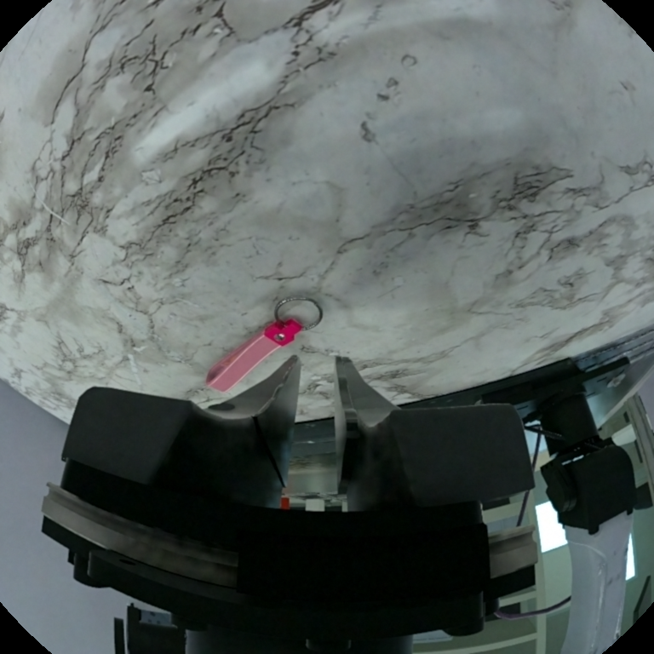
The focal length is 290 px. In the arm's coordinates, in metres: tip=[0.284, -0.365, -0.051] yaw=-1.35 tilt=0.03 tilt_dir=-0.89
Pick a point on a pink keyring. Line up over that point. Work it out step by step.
Pink keyring: at (279, 329)
Spot straight below the gripper: (319, 292)
Offset right in the picture ≈ -0.025 m
Offset up in the picture ≈ -0.025 m
Picture right, in the arm's axes = (cos(yaw), sin(yaw)) = (cos(-1.35), sin(-1.35)) = (0.219, -0.976)
Picture up, in the arm's axes = (-sin(yaw), cos(yaw)) = (0.976, 0.219)
Move = offset right * picture right + offset up * picture up = -0.025 * (0.219, -0.976) + (-0.025) * (0.976, 0.219) = (-0.030, 0.019) m
Goal = tip + move = (0.284, -0.365) + (-0.030, 0.019) = (0.254, -0.346) m
Distance to move = sqrt((-0.030)^2 + 0.019^2) = 0.036 m
Lined up before moving (within 0.02 m)? 0.036 >= 0.02, so no
